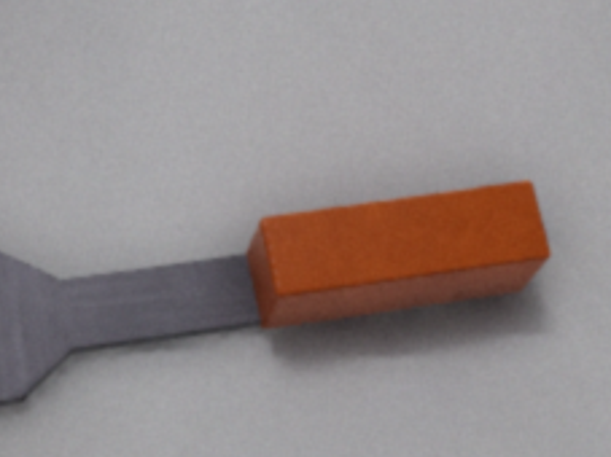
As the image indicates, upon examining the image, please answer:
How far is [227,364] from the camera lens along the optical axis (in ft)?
1.230

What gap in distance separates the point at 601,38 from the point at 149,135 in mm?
96

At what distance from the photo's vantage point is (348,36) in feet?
1.329

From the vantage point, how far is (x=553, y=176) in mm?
401

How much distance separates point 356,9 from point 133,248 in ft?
0.230

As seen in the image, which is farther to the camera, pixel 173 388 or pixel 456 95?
pixel 456 95

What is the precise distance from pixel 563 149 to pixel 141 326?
0.311 feet

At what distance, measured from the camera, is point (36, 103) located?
388 millimetres

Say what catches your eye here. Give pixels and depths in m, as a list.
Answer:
- wrench [213, 297]: 0.376 m

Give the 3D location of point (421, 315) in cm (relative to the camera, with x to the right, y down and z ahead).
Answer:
(2.2, 1.7, 38.5)

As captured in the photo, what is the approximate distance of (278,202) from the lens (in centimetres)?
38.9

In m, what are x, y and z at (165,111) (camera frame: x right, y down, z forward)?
(-0.027, -0.023, 0.392)

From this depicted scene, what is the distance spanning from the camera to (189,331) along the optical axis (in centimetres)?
37.2

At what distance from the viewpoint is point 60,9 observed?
39.6 centimetres

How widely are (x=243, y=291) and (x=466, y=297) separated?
0.142 ft

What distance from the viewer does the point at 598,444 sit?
0.382 metres

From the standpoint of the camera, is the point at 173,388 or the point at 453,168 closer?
the point at 173,388
